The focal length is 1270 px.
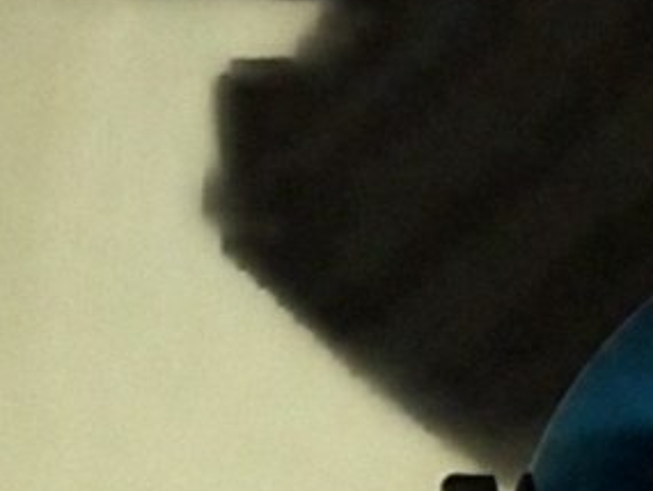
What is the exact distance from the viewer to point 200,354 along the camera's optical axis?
20.7cm

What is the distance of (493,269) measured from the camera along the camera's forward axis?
7.97 inches

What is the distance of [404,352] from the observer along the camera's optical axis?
0.206 metres

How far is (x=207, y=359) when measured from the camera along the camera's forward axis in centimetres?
20.7

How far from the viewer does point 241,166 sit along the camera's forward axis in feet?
0.653

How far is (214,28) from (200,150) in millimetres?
19

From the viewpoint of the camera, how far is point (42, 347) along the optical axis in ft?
0.678

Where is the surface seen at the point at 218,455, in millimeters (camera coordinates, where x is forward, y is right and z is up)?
(211, -18, -35)

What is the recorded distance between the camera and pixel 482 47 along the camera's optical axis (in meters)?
0.194

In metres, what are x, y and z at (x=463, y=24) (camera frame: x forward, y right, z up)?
(0.193, 0.021, 0.034)

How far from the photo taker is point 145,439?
21.0 centimetres

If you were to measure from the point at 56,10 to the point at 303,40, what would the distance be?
3.8 centimetres

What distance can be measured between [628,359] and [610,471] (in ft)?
0.043

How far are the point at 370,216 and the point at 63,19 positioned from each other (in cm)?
5.6

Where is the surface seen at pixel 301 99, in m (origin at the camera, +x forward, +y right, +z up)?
(0.197, -0.004, 0.022)

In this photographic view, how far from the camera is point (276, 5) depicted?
0.193m
